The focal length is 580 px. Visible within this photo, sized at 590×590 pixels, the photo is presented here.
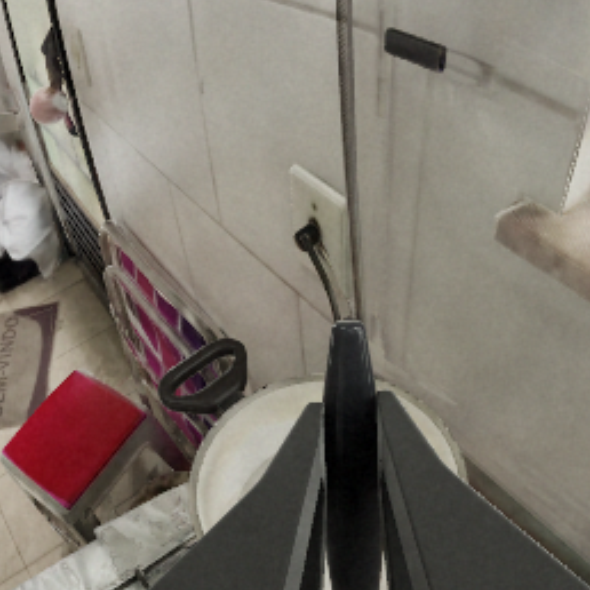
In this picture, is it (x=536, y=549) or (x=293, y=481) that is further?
(x=293, y=481)

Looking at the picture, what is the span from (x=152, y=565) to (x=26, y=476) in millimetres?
727

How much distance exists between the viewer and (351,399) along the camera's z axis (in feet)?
0.365

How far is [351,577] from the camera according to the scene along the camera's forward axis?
12.2cm

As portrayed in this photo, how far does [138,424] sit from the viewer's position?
3.592 ft

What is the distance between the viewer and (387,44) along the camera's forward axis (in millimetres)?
271

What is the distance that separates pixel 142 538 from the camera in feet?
1.504

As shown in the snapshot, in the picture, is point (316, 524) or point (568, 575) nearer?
point (568, 575)

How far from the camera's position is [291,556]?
64 millimetres

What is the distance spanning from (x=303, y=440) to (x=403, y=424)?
0.68 inches

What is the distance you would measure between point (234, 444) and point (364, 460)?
0.240m

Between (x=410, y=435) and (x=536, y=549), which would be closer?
(x=536, y=549)

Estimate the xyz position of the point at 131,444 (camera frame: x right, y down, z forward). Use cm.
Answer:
(-32.9, 29.0, 108.6)

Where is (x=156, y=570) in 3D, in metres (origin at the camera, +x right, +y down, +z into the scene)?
(-0.123, 0.229, 0.440)

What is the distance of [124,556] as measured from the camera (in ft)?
1.469

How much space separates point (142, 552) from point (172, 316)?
0.611 metres

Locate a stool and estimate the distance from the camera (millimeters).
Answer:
(65,451), 1053 millimeters

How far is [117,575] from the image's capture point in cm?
43.7
